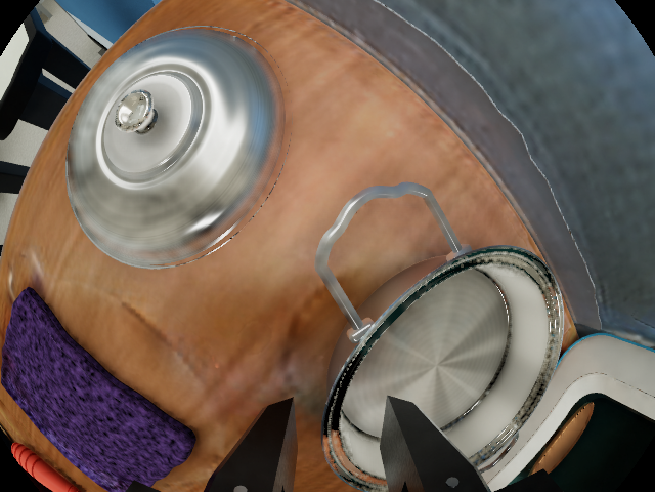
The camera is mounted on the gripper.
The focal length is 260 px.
Input: Estimate depth: the silver pot seen at [445, 338]. Give it in m. A rough figure will do.
Output: 0.09m
Input: in the picture how much farther away the spot at [370, 231] is than the silver lid seen at [177, 133]
Give it in m. A rough figure will do.
Output: 0.02m
Input: How far is the purple cloth seen at [58, 367] from where the picture was taken, in m? A rough figure will do.
Output: 0.06m
